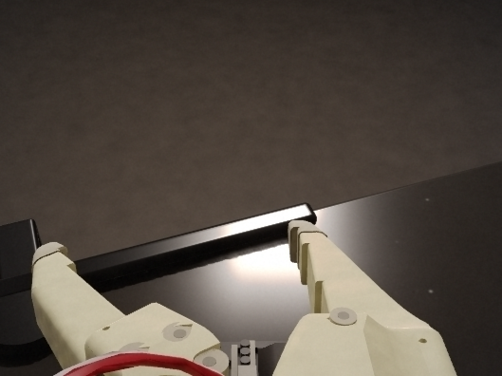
Which is more near to the fingers, the surface at 179,244 or the surface at 18,252? The surface at 179,244.
How long is a straight line from the fingertips to the surface at 492,253? 12.7 centimetres.
